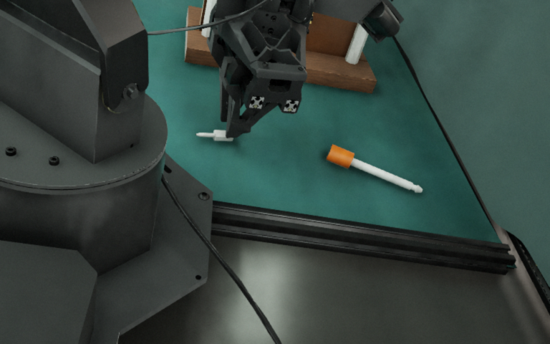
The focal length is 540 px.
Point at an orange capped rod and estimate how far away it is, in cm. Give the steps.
Position in the image: (338, 153)
Edges: (328, 151), (422, 190)
Span in pixels = √((422 − 328)² + (190 − 151)²) = 102 px
Physical span ≈ 10.1 cm
Depth = focal length × physical span / span in pixels = 540 × 10.1 / 102 = 53.5 cm
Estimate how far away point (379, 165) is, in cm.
56.3
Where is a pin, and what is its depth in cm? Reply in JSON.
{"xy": [220, 133], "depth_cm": 51.9}
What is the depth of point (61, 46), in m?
0.27
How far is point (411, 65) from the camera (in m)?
0.79
